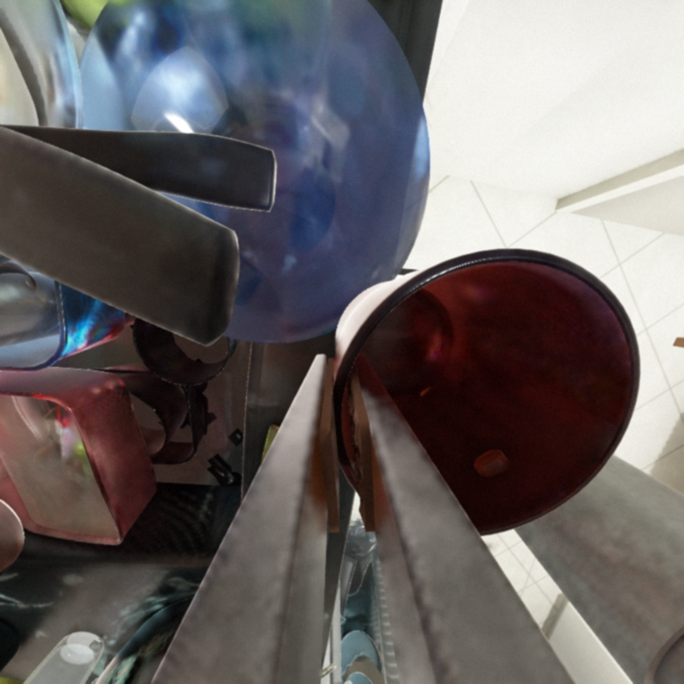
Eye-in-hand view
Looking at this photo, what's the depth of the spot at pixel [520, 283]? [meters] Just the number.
0.072
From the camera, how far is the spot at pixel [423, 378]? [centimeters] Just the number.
16.5
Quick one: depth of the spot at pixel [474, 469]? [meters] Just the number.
0.092
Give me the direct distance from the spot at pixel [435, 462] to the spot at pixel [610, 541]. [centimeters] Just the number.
24.3
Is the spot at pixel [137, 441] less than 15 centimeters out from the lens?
No.
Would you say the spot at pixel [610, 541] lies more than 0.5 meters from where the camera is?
No.
